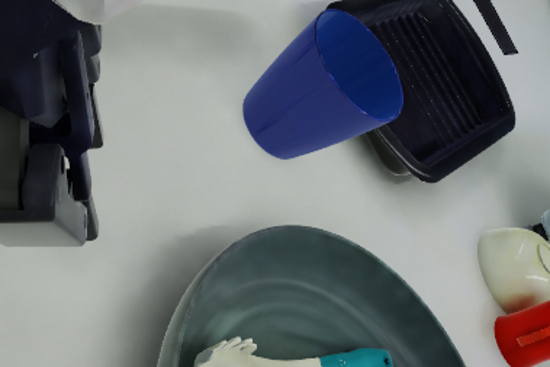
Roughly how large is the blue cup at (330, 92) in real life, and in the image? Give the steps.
Actual size ≈ 9.9 cm
Opposite edges: (270, 153), (380, 43)
Size in pixels = √((380 - 270)² + (153 - 43)²) = 156 px
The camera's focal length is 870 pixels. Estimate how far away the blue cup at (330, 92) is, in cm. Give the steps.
Depth = focal length × actual size / size in pixels = 870 × 9.9 / 156 = 55.2 cm
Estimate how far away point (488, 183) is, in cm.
75.7
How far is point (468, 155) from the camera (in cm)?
68.7
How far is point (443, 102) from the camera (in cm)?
75.9
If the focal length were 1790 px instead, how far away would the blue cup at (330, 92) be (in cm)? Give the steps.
Depth = focal length × actual size / size in pixels = 1790 × 9.9 / 156 = 113.6 cm
